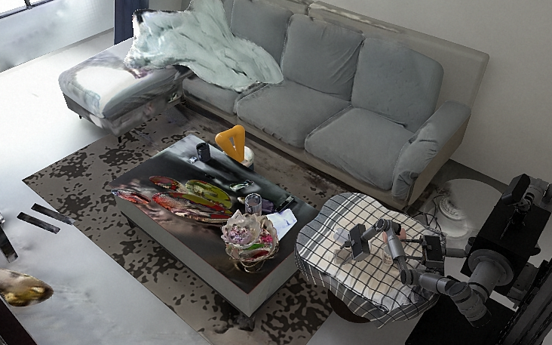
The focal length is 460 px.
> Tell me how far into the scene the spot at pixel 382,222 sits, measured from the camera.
6.7 ft
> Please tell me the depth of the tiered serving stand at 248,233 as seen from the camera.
7.2 ft
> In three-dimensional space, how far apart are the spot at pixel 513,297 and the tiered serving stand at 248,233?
3.8 ft
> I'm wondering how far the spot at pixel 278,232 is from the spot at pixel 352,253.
1.7 ft
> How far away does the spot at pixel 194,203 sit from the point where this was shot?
8.6 ft
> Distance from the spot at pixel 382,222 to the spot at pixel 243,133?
4.4 ft
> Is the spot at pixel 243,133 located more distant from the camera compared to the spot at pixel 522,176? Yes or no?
yes
